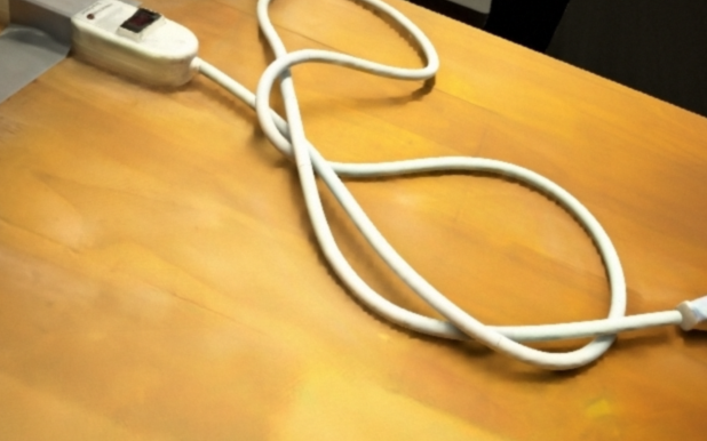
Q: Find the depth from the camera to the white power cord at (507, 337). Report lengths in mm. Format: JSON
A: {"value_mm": 389}
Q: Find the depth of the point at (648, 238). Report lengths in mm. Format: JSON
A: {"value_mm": 514}
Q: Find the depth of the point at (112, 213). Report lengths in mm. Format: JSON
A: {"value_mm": 402}
